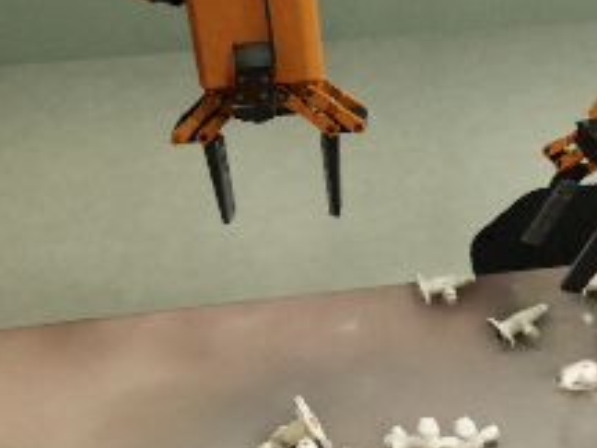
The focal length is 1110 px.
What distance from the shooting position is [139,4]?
8.728 feet

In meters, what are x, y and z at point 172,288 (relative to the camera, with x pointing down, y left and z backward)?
(0.125, 0.240, -2.146)

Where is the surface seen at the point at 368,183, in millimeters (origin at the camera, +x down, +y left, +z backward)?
(-84, -148, -2304)

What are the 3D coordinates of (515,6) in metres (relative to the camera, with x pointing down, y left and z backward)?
(-0.521, -0.521, -2.632)

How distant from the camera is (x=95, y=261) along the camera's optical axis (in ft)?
7.31

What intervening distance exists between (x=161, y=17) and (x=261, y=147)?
0.48 metres

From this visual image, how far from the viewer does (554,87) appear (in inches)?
97.44

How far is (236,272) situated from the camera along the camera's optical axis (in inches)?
84.96

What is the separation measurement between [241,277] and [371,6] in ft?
2.78

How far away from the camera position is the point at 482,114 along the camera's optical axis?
7.976 ft

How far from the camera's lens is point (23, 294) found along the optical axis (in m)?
2.18

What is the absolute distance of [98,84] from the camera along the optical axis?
8.815 ft

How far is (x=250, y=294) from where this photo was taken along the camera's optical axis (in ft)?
6.92

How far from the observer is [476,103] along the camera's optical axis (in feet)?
8.08

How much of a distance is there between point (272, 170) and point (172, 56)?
531 millimetres

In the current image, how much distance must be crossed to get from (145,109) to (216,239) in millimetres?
500
